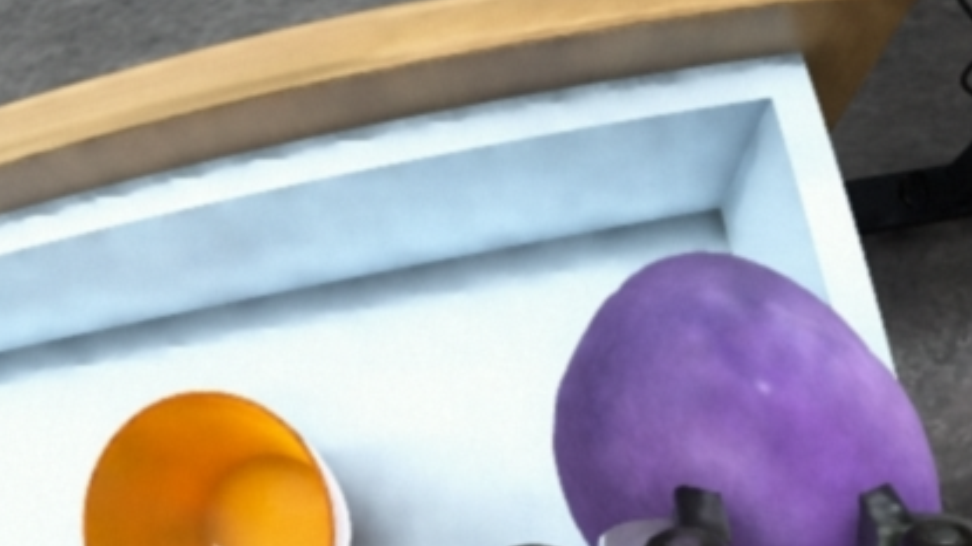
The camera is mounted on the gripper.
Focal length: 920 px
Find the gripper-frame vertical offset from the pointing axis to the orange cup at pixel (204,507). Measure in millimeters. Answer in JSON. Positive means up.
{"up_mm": -66}

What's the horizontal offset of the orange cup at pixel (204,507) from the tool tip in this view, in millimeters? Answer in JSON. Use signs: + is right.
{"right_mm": -169}

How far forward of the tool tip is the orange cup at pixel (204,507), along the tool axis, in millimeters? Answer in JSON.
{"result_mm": 116}

